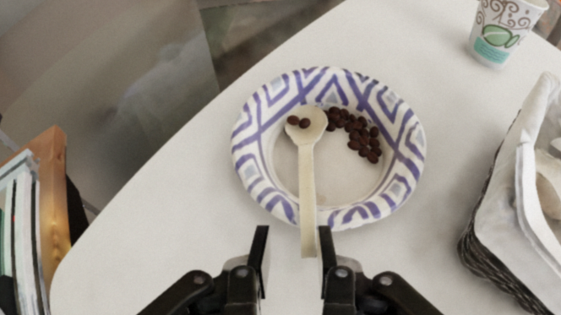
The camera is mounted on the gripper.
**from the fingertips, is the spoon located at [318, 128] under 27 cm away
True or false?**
true

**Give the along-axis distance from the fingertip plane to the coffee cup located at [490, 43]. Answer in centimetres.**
18.3

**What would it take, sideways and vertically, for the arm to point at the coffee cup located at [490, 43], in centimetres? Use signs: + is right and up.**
[+23.7, +14.0]

